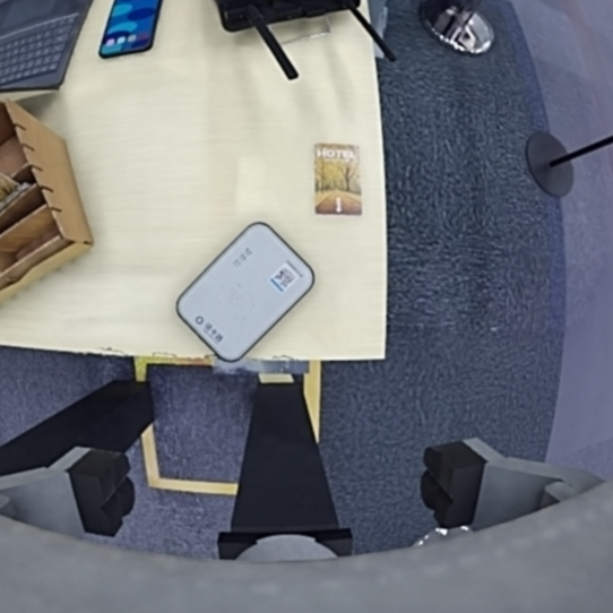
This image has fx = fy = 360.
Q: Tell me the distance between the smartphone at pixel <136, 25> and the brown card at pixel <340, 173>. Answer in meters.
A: 0.353
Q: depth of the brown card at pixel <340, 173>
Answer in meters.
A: 0.376
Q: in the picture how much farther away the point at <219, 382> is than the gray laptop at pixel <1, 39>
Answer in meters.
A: 0.802
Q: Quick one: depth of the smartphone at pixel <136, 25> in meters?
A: 0.333
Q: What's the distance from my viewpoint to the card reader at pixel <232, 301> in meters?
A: 0.355
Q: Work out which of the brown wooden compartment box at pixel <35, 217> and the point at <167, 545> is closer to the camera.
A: brown wooden compartment box at pixel <35, 217>
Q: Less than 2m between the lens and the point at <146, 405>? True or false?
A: True.
